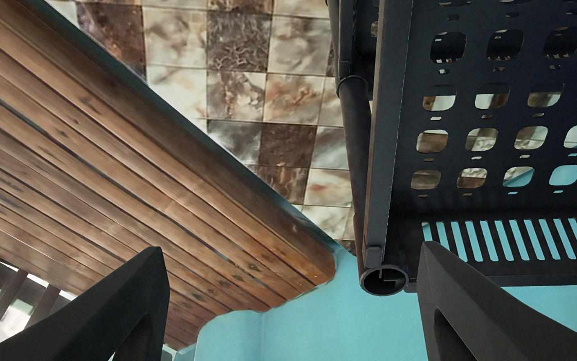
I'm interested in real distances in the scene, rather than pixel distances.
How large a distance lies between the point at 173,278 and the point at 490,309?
2.499ft

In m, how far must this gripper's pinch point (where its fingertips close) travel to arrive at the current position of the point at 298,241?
0.641

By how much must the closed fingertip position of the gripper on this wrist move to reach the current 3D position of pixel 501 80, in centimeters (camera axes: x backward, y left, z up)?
(-7.2, -7.8, 5.6)

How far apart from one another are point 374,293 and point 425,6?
0.116 m

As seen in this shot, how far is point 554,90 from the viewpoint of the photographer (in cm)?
32.5

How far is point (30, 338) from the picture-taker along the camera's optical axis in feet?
0.232

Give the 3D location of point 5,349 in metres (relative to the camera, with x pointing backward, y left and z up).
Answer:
(-0.068, 0.038, -0.023)

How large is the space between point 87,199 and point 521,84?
61.8 centimetres

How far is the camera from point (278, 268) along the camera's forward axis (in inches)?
30.52

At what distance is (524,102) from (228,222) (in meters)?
0.555

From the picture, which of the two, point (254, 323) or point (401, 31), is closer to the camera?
point (401, 31)

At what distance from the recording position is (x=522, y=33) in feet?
1.099

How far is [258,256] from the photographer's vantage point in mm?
757

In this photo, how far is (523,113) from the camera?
0.641 feet

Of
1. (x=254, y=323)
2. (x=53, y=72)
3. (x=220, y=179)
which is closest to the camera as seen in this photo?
(x=53, y=72)

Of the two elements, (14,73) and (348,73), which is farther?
(14,73)

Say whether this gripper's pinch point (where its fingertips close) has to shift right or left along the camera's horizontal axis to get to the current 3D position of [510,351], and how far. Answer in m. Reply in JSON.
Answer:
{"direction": "right", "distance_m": 0.029}

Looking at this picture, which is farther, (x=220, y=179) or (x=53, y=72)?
(x=220, y=179)

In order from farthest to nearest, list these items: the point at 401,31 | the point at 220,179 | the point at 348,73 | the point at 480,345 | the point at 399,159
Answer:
the point at 220,179, the point at 348,73, the point at 399,159, the point at 401,31, the point at 480,345

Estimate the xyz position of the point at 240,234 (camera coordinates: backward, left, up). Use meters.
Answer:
(-0.727, 0.069, -0.078)

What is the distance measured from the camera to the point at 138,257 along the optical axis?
0.338 ft

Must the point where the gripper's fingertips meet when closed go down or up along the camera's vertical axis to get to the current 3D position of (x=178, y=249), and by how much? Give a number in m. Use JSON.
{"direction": "down", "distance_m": 0.083}

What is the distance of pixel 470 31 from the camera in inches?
6.85

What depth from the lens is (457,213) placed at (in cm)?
23.0

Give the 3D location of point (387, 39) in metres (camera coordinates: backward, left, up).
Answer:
(-0.141, -0.028, 0.040)

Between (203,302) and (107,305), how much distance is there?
782 millimetres

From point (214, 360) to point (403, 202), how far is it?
65.4 centimetres
